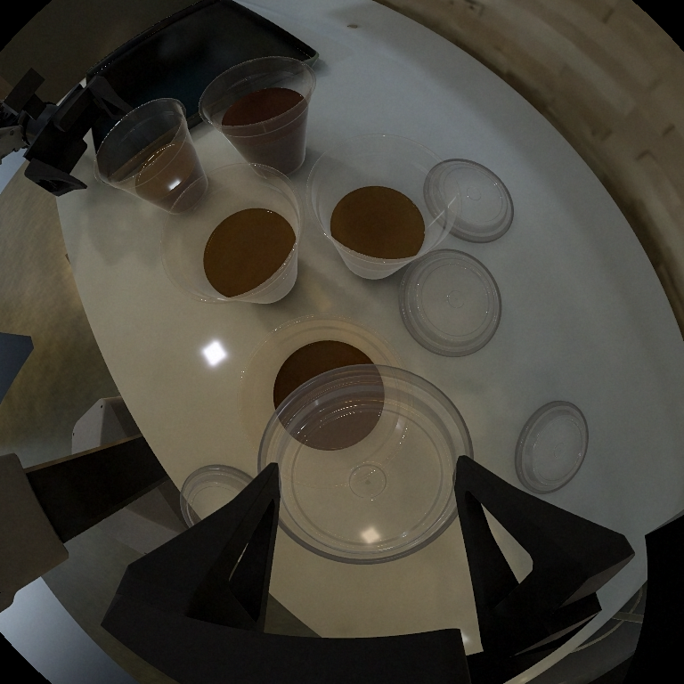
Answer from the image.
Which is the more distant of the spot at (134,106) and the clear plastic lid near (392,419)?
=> The spot at (134,106).
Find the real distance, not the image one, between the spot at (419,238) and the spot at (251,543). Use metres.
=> Around 0.207 metres.
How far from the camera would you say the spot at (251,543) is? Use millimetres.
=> Around 92 millimetres.
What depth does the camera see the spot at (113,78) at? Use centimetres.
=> Around 28.7 centimetres.
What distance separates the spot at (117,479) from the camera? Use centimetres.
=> Around 42.2 centimetres.
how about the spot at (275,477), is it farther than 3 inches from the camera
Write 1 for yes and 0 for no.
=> 1
